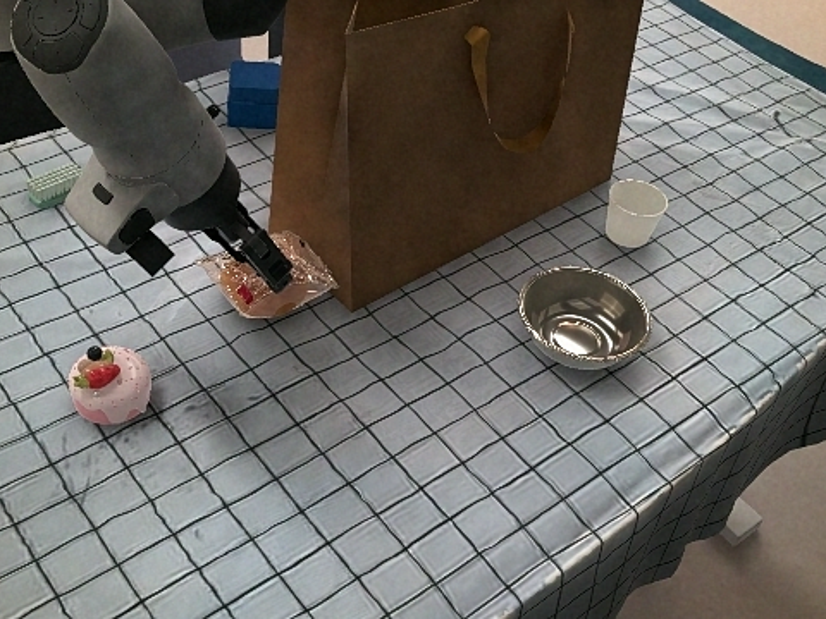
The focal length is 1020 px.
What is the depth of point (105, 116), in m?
0.686
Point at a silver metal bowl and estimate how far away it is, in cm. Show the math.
Location: (570, 308)
Opposite edges: (520, 318), (651, 318)
Size in the image = 651 − 520 = 131 px
True size ≈ 13.0 cm
Depth = focal length × true size ÷ size in the image = 1020 × 13.0 ÷ 131 = 101.2 cm
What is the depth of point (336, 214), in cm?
95.9
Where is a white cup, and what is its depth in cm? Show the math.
Location: (639, 196)
Opposite edges: (633, 247), (640, 180)
Size in the image = √((640 − 633)² + (247 − 180)²) = 67 px
True size ≈ 7.6 cm
Depth = focal length × true size ÷ size in the image = 1020 × 7.6 ÷ 67 = 115.7 cm
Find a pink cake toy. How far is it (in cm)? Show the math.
Location: (119, 386)
Opposite edges: (69, 385), (151, 385)
Size in the image = 151 − 69 = 82 px
True size ≈ 6.7 cm
Depth = focal length × true size ÷ size in the image = 1020 × 6.7 ÷ 82 = 83.3 cm
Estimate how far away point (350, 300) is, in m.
0.991
